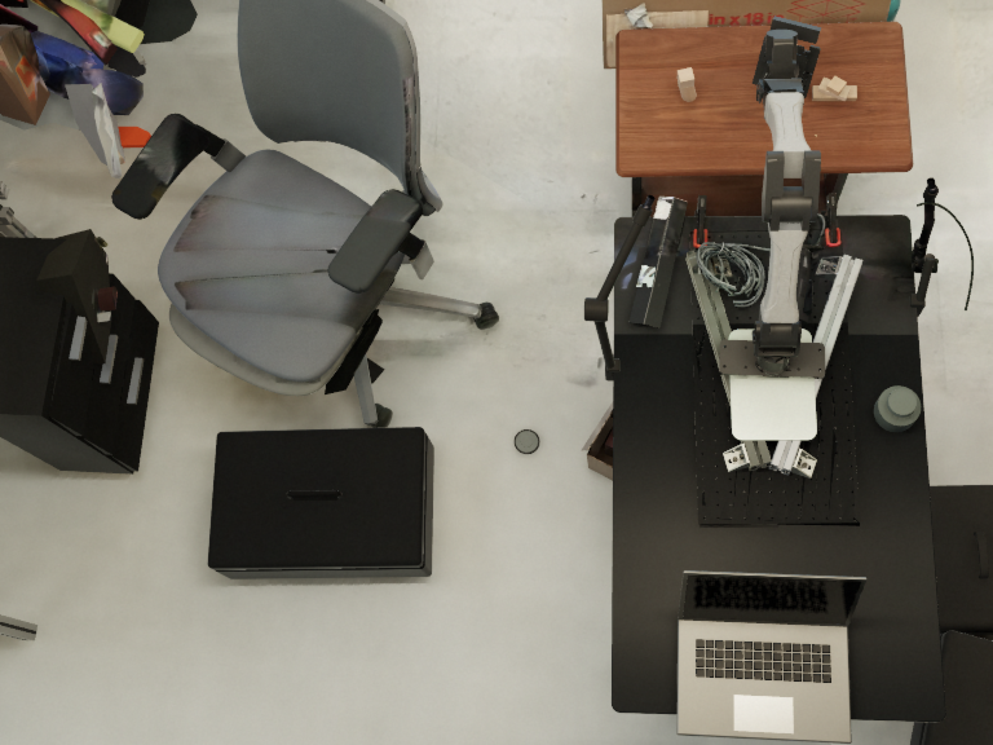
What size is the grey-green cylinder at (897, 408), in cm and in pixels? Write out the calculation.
Physical span ≈ 9.4 cm
Edge pixels: (880, 426), (913, 392)
Span in the image = √((913 − 880)² + (426 − 392)²) = 47 px
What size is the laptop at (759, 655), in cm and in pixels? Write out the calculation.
Physical span ≈ 31.0 cm
Edge pixels: (677, 651), (849, 660)
Span in the image = √((849 − 677)² + (660 − 651)²) = 172 px
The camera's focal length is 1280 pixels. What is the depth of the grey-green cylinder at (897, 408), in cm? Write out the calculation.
Distance from the camera = focal length × physical span ÷ span in the image = 1280 × 9.4 ÷ 47 = 256.0 cm
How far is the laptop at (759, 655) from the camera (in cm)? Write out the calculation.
Distance from the camera = focal length × physical span ÷ span in the image = 1280 × 31.0 ÷ 172 = 230.7 cm
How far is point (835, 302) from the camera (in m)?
2.53
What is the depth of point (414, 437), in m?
3.12
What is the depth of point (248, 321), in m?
2.86
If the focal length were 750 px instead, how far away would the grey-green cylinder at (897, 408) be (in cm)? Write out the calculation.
Distance from the camera = focal length × physical span ÷ span in the image = 750 × 9.4 ÷ 47 = 150.0 cm
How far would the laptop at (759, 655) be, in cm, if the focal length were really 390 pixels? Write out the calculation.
Distance from the camera = focal length × physical span ÷ span in the image = 390 × 31.0 ÷ 172 = 70.3 cm
